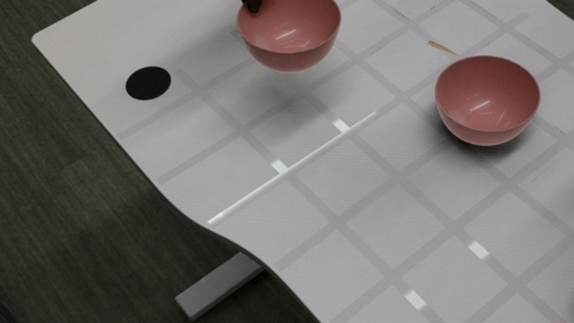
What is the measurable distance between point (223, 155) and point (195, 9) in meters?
0.272

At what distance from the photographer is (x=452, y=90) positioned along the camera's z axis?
0.922m

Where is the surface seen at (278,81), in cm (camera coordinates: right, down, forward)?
(-1.1, -10.3, 99.5)

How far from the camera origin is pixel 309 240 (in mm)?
844

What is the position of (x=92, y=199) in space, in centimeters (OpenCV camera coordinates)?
(-44.9, 8.9, 178.8)

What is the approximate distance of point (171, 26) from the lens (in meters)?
1.079

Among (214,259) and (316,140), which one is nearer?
(316,140)

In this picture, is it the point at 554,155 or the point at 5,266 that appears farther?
the point at 5,266

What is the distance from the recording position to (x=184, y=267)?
1654mm

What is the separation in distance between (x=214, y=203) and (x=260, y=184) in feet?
0.192

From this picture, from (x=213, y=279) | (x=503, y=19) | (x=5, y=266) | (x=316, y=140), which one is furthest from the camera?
(x=5, y=266)

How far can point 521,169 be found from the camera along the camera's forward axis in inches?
34.49

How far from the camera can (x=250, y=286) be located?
5.286 ft

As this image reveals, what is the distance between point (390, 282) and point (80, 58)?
53.5 cm

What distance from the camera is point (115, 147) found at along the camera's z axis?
1.879m

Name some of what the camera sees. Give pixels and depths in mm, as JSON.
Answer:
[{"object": "pink bowl", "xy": [505, 87], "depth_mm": 919}]

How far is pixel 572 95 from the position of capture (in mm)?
935

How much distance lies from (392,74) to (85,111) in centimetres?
117.2
